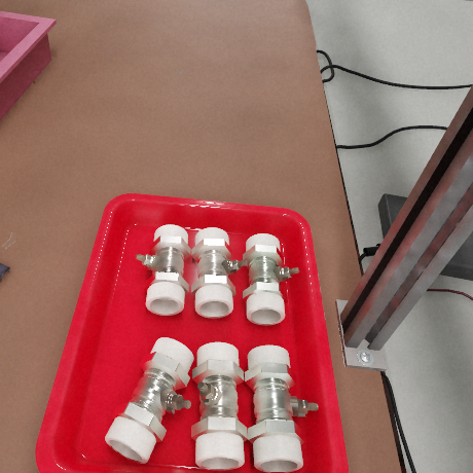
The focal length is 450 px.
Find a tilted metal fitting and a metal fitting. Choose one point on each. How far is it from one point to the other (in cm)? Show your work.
Tilted metal fitting: pixel (161, 369), depth ~ 42.2 cm
Metal fitting: pixel (217, 391), depth ~ 40.4 cm
Gap across the image ~ 5.3 cm
Depth gap = 42.2 - 40.4 = 1.8 cm
Straight-line distance = sqrt(gap across the image**2 + depth gap**2) = sqrt(5.3**2 + 1.8**2) = 5.6 cm
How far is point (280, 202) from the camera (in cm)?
65.5
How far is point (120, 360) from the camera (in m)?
0.464
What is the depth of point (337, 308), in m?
0.529
